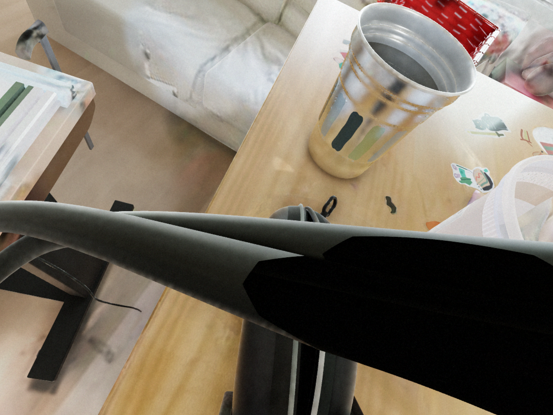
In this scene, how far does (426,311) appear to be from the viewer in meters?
0.017

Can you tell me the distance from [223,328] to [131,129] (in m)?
1.375

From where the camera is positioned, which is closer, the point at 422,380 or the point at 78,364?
the point at 422,380

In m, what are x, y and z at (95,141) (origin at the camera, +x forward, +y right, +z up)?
(1.249, -0.807, 0.296)

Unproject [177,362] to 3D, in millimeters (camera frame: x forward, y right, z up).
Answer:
(183, -65, -102)

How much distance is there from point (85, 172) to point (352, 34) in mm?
1289

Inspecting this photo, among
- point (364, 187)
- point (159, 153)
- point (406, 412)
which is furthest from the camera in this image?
point (159, 153)

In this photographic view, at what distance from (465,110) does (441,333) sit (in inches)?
20.15

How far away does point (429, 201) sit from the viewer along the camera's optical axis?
1.045ft

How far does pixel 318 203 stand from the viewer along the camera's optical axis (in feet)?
0.899

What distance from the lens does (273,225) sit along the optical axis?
0.068 feet

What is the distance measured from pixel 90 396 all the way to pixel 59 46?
1601 millimetres

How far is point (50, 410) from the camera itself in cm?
81.6

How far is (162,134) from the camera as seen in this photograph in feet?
4.475

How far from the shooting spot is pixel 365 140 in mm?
241

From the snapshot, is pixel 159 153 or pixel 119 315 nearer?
pixel 119 315

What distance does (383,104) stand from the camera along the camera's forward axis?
20.7 centimetres
